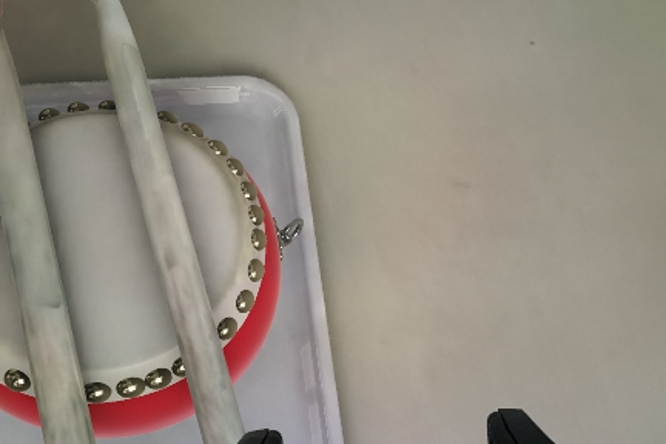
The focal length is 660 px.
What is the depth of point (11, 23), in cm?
39.2
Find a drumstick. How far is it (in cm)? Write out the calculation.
Location: (176, 273)
Endpoints: (146, 226), (184, 216)
Apparent size = √((184 − 146)² + (226 − 216)²) = 39 px
Actual size ≈ 1.4 cm
Distance = focal length × actual size ÷ apparent size = 660 × 1.4 ÷ 39 = 23.7 cm
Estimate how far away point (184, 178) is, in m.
0.27
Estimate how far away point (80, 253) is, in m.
0.25
